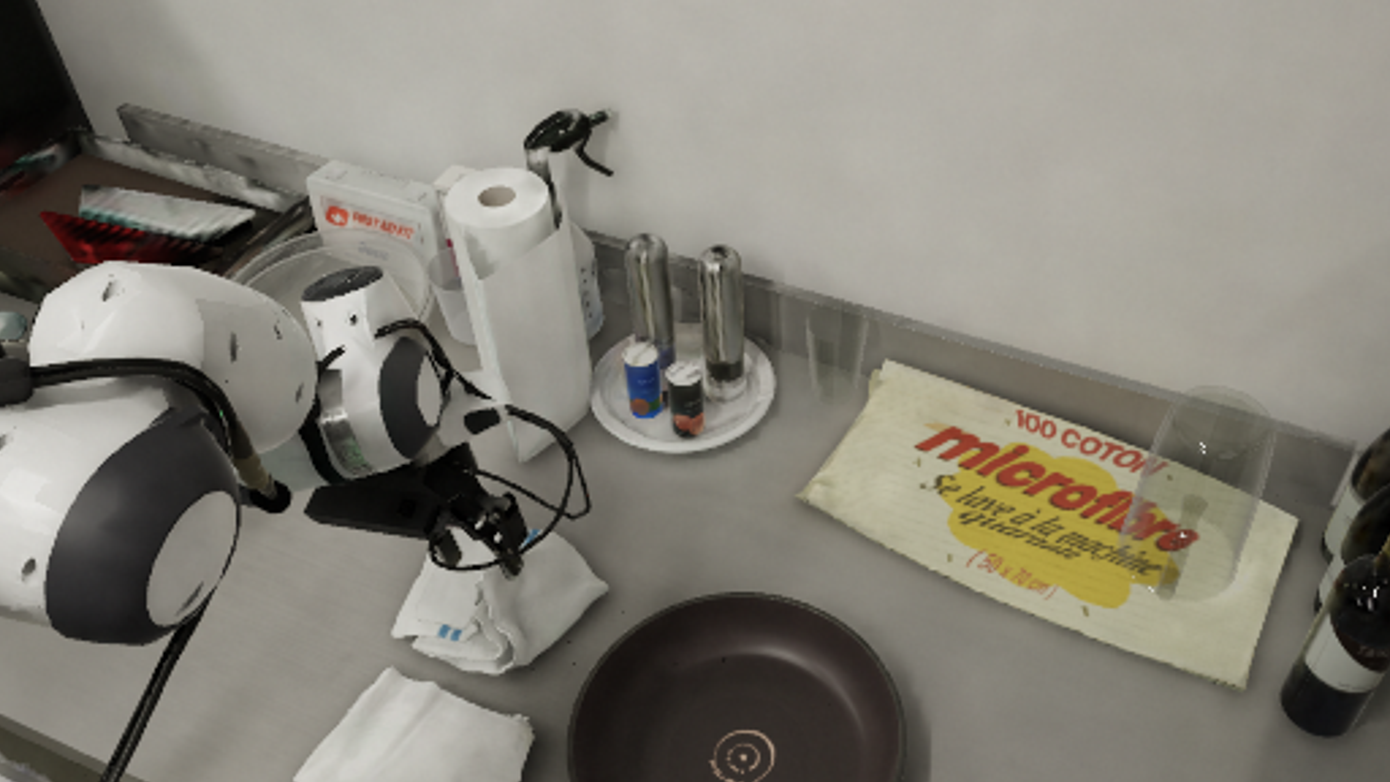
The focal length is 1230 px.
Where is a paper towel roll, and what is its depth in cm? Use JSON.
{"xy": [500, 245], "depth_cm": 134.3}
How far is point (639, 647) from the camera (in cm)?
122.8
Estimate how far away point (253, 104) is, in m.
1.723
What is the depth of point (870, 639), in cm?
128.3
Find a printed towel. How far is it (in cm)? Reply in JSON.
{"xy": [1049, 495], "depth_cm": 141.9}
